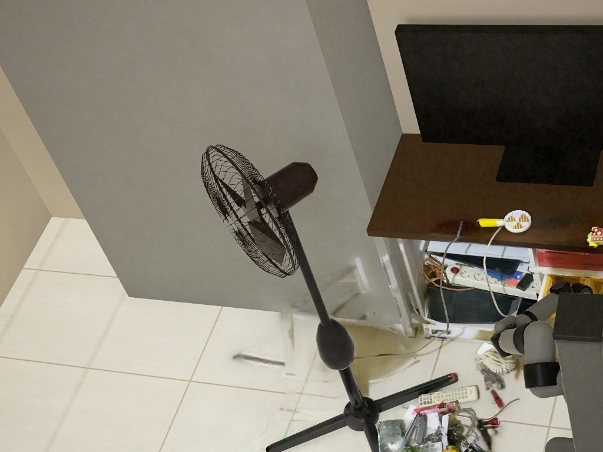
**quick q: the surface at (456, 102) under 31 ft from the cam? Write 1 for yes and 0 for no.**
1

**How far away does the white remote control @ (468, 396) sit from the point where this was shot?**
About 14.0 ft.

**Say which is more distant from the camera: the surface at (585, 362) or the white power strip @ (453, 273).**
The farther one is the white power strip @ (453, 273).

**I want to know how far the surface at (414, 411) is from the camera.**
The depth is 14.1 ft.

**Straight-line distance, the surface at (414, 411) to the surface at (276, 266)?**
~3.1 ft

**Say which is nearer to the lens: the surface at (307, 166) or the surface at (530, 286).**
The surface at (307, 166) sits closer.

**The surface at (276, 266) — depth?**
About 11.9 ft from the camera.

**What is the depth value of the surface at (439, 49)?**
Roughly 12.6 ft.

